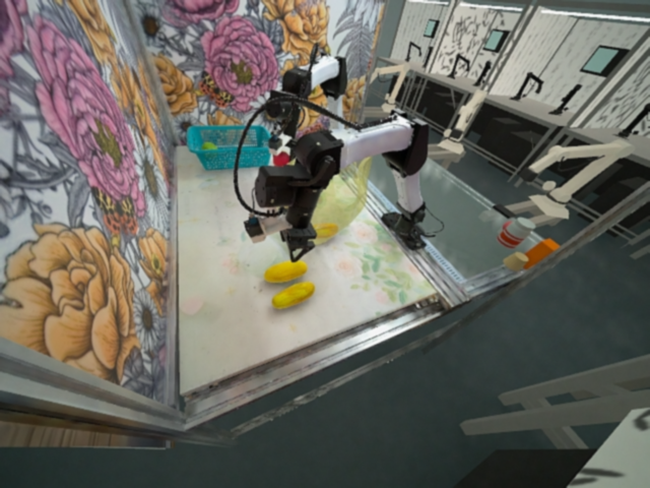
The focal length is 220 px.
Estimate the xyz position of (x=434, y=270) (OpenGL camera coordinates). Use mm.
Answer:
(376, -93, -758)

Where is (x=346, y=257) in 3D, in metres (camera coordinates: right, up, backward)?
(0.073, -0.046, -0.732)

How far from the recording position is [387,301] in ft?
2.096

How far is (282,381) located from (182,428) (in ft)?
0.660

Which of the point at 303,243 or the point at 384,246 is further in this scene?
the point at 384,246

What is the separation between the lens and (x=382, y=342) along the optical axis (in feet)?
2.009

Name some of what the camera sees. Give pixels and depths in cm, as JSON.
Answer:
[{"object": "blue plastic basket", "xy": [194, 132], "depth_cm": 101.5}, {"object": "jar", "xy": [512, 233], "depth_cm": 83.8}, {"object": "yellow long fruit", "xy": [289, 295], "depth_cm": 56.1}]

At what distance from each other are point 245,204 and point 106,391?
33.3cm

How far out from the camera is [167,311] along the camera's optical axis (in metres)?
0.550

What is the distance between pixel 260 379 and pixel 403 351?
0.892m

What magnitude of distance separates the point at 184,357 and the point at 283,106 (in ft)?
2.294

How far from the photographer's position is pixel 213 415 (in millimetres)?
454

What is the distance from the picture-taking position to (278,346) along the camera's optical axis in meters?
0.516

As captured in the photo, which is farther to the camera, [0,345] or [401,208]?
[401,208]

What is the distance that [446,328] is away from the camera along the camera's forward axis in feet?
4.184

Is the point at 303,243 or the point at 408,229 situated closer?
the point at 303,243

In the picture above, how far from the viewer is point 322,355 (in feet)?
1.844

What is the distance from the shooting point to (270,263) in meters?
0.673
